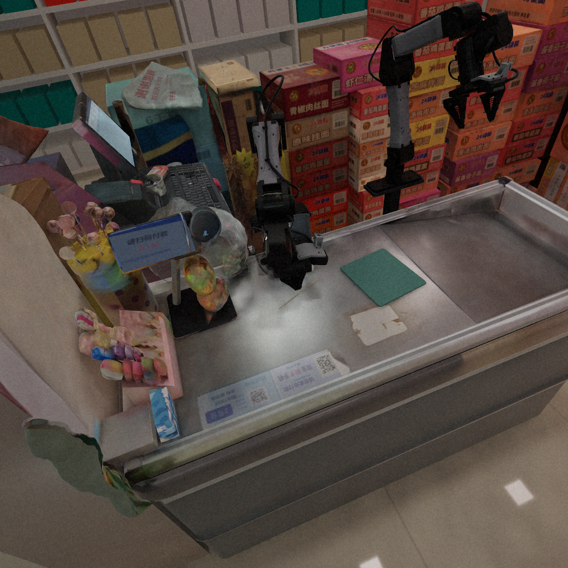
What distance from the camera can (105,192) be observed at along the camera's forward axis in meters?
1.008

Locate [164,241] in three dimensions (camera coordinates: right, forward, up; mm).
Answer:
(-268, 823, 96)

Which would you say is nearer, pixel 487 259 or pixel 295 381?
pixel 295 381

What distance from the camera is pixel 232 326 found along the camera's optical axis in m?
0.954

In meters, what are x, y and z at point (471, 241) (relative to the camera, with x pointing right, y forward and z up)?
(0.598, 1.174, 0.137)

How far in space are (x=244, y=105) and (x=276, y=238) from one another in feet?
3.033

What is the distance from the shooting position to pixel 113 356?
75.0 centimetres

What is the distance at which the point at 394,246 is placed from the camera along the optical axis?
1.118 metres

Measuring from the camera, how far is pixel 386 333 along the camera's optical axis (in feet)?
2.909

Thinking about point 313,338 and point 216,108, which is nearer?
point 313,338

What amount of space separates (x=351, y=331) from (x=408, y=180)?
2.439ft

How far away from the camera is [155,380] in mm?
770

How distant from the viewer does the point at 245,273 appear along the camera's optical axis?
108.0cm

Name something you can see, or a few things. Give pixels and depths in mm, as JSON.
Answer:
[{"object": "wrapped candy", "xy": [113, 373], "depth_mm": 709}, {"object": "black monitor", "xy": [122, 152], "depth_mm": 1072}, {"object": "green mat", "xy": [372, 280], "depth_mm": 1012}]

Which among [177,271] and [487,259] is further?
[487,259]

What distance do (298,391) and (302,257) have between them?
30.9 centimetres

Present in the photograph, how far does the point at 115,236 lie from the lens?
0.790m

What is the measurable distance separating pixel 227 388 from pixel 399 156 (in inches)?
37.48
